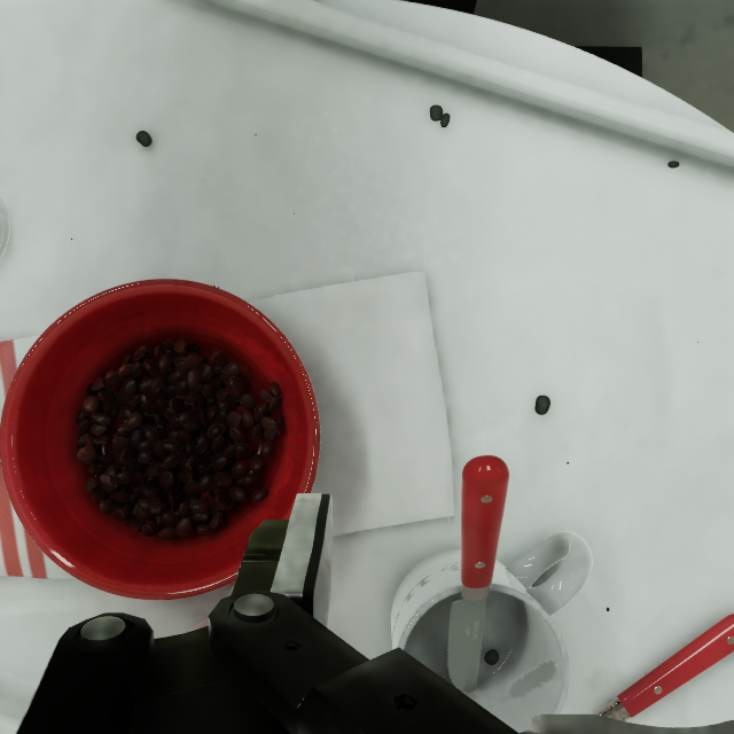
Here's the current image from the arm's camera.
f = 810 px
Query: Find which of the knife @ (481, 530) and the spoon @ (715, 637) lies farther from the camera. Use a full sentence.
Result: For the knife @ (481, 530) versus the spoon @ (715, 637), the deeper object is the spoon.
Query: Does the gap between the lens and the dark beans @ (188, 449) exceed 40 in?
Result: No
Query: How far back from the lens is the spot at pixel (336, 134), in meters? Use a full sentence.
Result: Looking through the camera, the spot at pixel (336, 134) is about 0.483 m away.
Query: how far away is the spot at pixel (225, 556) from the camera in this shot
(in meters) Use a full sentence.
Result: Looking through the camera, the spot at pixel (225, 556) is about 0.424 m away.
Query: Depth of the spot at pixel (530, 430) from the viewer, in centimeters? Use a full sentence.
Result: The camera is separated from the spot at pixel (530, 430) by 47.2 cm.
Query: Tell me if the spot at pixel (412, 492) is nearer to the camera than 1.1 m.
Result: Yes
